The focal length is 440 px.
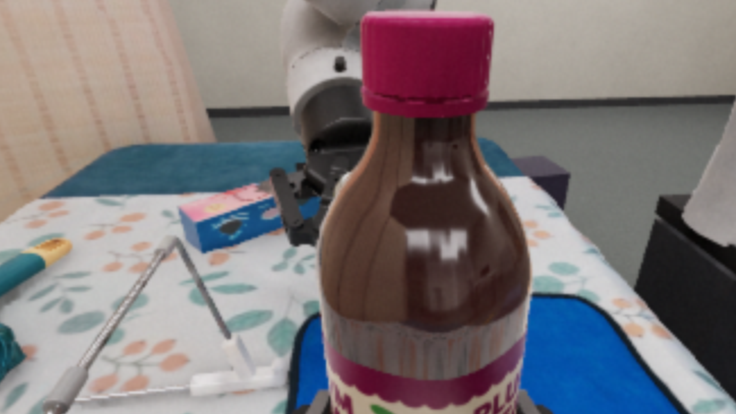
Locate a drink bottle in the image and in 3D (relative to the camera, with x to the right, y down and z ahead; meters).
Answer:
(408, 317), at (0.010, 0.025, 0.101)

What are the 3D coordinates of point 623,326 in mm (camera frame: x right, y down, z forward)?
(231, 107, 372)

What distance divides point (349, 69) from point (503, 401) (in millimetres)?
321

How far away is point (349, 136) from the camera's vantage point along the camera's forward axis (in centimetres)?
36.5

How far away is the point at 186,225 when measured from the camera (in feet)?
1.719

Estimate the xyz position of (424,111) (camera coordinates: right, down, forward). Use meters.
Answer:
(0.013, -0.020, 0.095)

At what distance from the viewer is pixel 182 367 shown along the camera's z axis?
1.206 ft

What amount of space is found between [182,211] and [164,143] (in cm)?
41.3

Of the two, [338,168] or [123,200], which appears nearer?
[338,168]

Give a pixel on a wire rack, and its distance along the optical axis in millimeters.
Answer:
(243, 363), 332 millimeters

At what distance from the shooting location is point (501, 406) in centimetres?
12.3

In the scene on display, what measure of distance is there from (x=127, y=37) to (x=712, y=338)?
97.7 centimetres

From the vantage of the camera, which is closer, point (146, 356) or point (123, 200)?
point (146, 356)

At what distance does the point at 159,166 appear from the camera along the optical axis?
0.778 meters

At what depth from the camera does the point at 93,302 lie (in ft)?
1.487

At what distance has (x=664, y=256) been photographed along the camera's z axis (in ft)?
1.759

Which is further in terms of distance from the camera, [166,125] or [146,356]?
[166,125]

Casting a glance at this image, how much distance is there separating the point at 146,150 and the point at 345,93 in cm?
60.5

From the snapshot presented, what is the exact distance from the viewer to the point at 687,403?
0.299 metres
